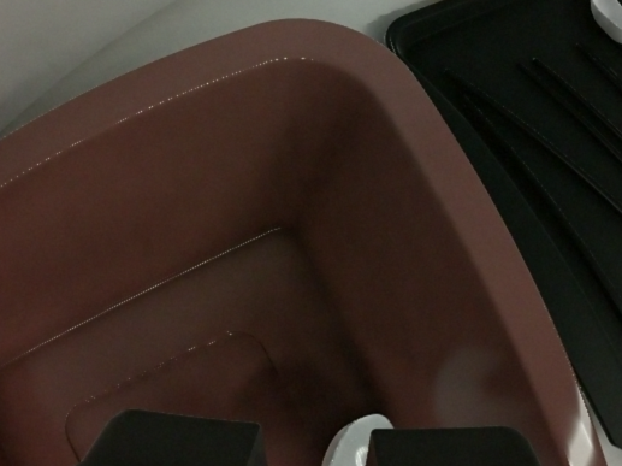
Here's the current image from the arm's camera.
What's the distance to the white spoon at x=605, y=6 from the camera position? Use cm. Roughly is fine. Answer in JSON.
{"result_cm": 25}
What's the distance to pixel x=259, y=64 from the camera position? Use cm. Roughly is fine. Answer in JSON.
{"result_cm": 10}
What's the distance to pixel x=94, y=202 from the camera position? Use cm. Roughly is fine. Answer in JSON.
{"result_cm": 11}
What's the distance to pixel x=45, y=245 from the camera position? Use cm. Roughly is fine. Answer in JSON.
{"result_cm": 12}
What's the distance to pixel x=437, y=355 from the camera position? Use cm. Roughly is fine. Answer in JSON.
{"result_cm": 12}
What's the distance to pixel x=122, y=352 from the camera position? Use cm. Roughly is fine. Answer in JSON.
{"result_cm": 16}
What's the camera's distance to pixel x=368, y=417? Use cm. Roughly is fine. Answer in JSON.
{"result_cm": 14}
